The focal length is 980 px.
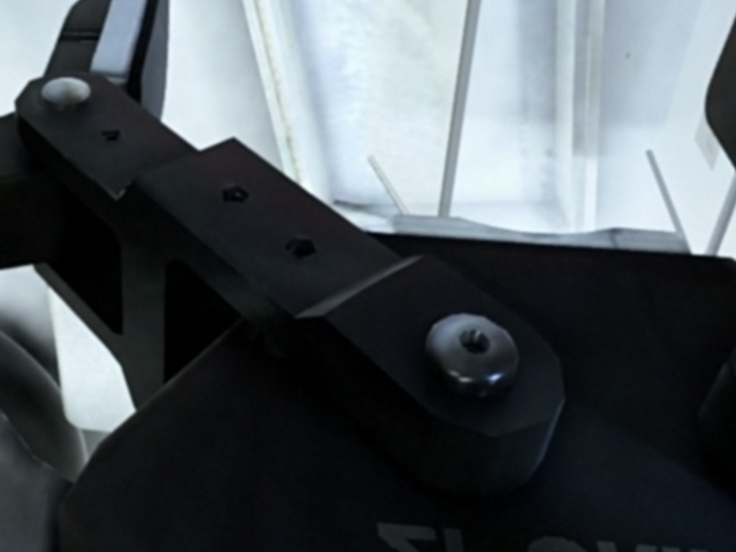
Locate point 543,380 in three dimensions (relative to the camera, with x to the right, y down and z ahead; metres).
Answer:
(0.012, 0.007, 0.074)

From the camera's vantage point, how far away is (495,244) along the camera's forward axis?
9.9 centimetres

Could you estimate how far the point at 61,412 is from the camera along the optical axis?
45.3 centimetres

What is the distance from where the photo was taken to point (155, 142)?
101 millimetres

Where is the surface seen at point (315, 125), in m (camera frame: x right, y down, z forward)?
(-0.018, -0.051, 0.331)

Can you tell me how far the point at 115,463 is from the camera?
73 mm

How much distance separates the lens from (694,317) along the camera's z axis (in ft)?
0.313

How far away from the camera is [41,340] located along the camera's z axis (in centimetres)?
45.4

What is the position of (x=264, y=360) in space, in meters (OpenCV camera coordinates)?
(-0.009, 0.007, 0.082)

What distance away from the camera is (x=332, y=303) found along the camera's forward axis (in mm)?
77

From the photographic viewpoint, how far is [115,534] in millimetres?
69

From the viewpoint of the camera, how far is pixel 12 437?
0.260ft
